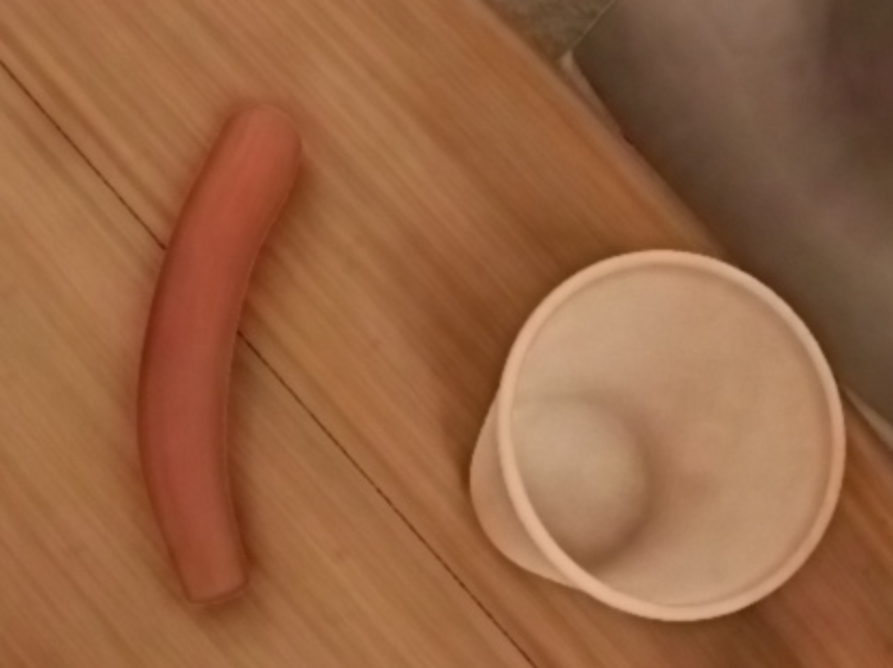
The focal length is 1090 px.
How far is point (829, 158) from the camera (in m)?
0.588
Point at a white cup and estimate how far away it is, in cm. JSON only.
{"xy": [669, 485], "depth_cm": 32.7}
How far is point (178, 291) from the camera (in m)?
0.311
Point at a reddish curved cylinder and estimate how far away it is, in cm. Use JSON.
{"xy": [223, 201], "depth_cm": 31.5}
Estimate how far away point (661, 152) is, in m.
0.687
